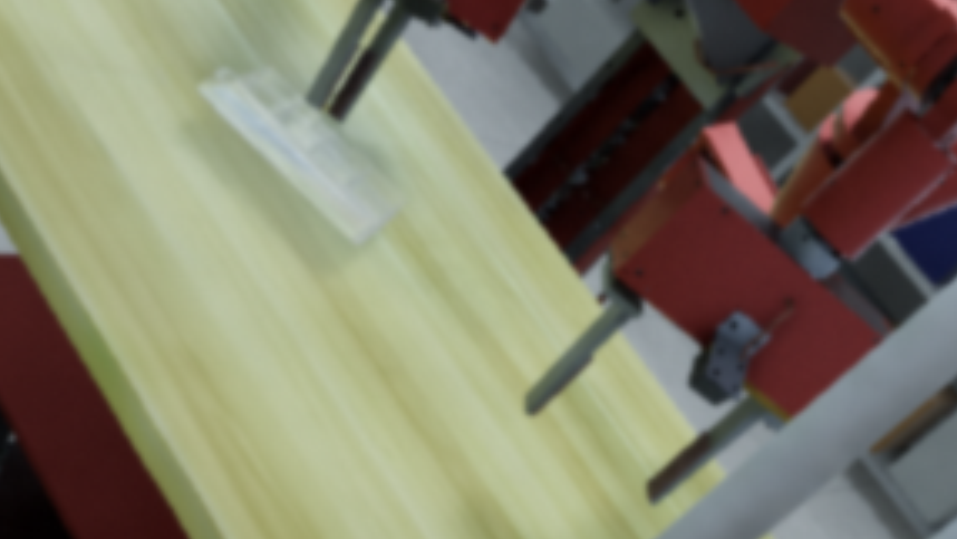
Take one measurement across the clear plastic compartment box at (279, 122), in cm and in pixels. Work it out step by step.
Real size ≈ 16.6 cm
Endpoints: (221, 67), (384, 224)
Size in pixels = √((384 - 221)² + (224 - 67)²) = 226 px
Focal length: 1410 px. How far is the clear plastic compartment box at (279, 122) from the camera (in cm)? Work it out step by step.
Depth = focal length · real size / size in pixels = 1410 · 16.6 / 226 = 103.6 cm
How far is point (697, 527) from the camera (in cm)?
48.4
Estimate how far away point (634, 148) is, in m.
1.529
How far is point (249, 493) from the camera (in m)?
0.725
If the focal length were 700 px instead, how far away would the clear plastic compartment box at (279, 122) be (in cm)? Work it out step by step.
Depth = focal length · real size / size in pixels = 700 · 16.6 / 226 = 51.4 cm
